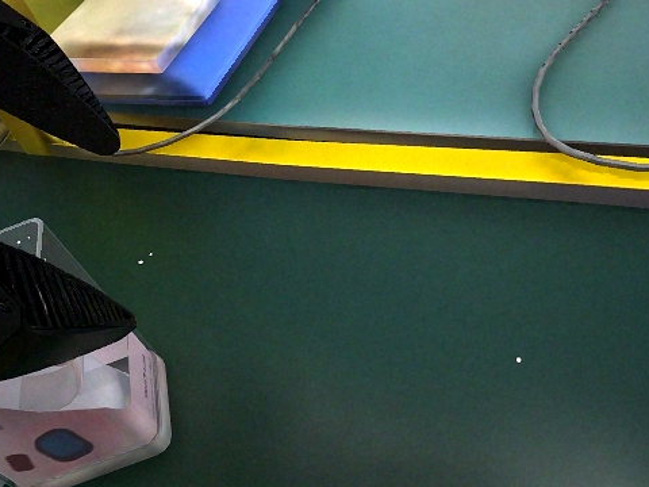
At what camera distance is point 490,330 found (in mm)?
365

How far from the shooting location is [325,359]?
1.247 feet

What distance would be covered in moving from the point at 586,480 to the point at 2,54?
300 millimetres

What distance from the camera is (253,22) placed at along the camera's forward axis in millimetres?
598

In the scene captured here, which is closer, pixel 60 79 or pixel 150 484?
pixel 60 79

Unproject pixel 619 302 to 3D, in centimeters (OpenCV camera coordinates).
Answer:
(15.6, 3.1, 35.6)

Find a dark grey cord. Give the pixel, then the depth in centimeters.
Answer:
(283, 42), 57.0 centimeters

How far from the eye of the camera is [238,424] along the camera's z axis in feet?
1.205

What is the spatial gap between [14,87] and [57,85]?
0.016m

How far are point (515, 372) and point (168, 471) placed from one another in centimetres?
19.2

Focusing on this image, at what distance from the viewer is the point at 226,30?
602 mm

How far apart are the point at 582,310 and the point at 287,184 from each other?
222mm

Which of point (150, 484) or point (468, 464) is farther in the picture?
point (150, 484)

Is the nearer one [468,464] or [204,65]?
[468,464]

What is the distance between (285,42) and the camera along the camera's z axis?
0.572 m

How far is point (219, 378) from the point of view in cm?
39.0

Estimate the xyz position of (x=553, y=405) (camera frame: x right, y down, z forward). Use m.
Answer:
(0.112, 0.079, 0.329)

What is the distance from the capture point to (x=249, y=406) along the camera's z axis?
37.3 centimetres
